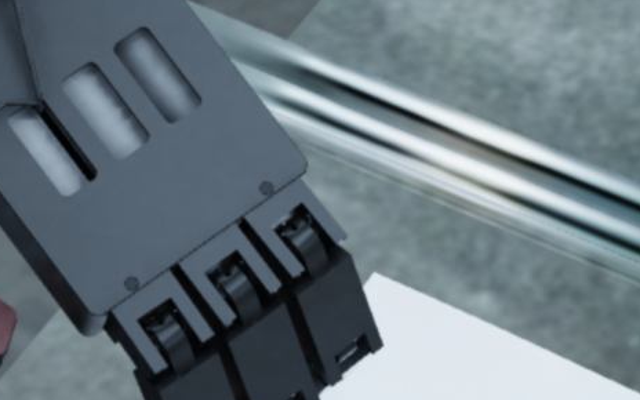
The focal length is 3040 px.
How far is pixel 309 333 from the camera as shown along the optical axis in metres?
1.209

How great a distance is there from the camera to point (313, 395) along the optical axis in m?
1.227

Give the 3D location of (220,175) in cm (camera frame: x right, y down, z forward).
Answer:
(-3.9, -0.9, 118.7)

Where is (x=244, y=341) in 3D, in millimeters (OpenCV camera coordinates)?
(-29, 55, 1187)

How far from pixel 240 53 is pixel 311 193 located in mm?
1276

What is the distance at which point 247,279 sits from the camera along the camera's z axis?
117.8 centimetres

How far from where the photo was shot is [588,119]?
247.6 cm

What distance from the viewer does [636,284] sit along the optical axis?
92.73 inches

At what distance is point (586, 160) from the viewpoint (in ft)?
8.018

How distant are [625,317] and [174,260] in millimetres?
1195

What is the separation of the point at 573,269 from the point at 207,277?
1.214 m

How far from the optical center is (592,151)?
96.52 inches

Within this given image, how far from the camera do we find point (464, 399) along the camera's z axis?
57.97 inches

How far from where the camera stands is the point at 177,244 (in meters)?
1.177

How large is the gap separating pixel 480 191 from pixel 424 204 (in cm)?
5.4

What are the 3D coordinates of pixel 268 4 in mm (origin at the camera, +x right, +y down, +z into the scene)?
(-43, -163, 2547)
